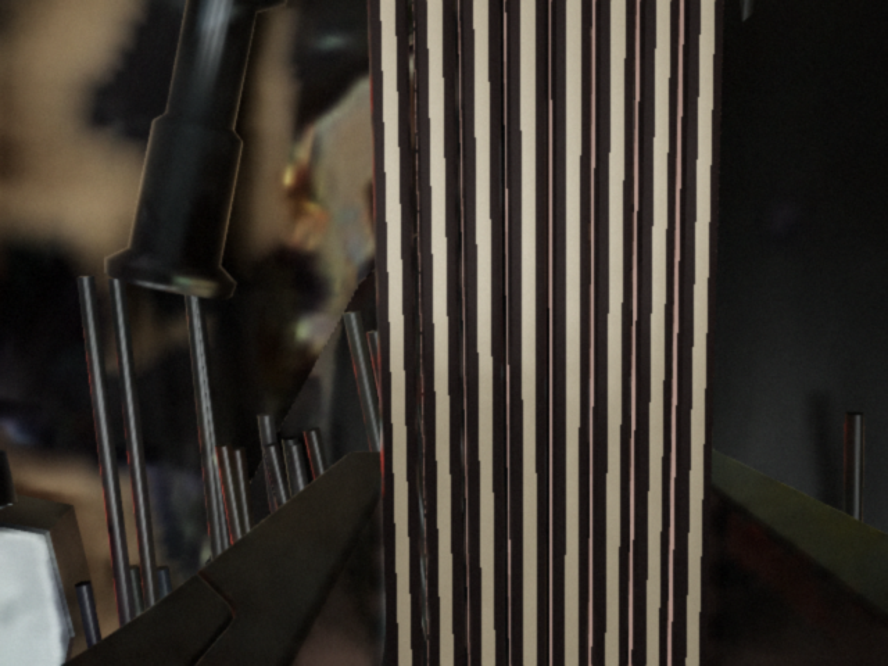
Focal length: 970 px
sideways + vertical offset from gripper axis to the spot at (188,90)
Measure in inches. Return JSON. Use signs: + is right and up. -> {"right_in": -2.2, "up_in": 1.3}
Looking at the gripper, is the spot at (126,383) off to its left or its right? Return JSON. -> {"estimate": "left"}
In this picture, the spot at (93,357) is left of the gripper or right? Return JSON. -> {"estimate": "left"}
How much distance separates the camera from the spot at (126,383)? Measure in inches. Return JSON. -> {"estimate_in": 7.8}
How far is the spot at (93,357) in front of your fingers, counting only the direction they point? Measure in inches. Return JSON. -> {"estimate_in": 3.5}
